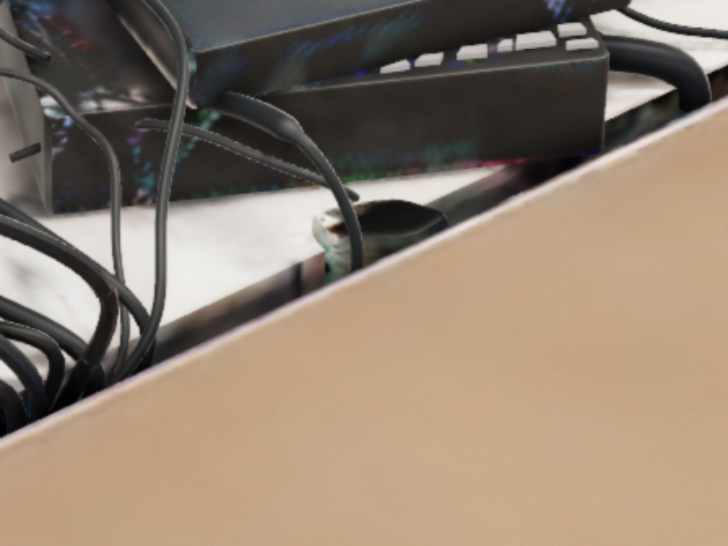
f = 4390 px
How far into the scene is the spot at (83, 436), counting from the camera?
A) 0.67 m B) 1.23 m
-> B
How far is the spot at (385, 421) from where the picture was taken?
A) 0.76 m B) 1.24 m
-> B
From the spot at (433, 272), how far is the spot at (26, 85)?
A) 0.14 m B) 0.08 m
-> A
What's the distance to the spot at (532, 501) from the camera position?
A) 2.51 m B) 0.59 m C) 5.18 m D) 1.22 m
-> D
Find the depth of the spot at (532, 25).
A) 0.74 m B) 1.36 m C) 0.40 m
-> B
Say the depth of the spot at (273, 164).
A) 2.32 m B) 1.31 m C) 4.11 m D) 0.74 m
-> B
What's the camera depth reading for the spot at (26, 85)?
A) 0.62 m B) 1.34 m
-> B
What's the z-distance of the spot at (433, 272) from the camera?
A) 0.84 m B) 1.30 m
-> B
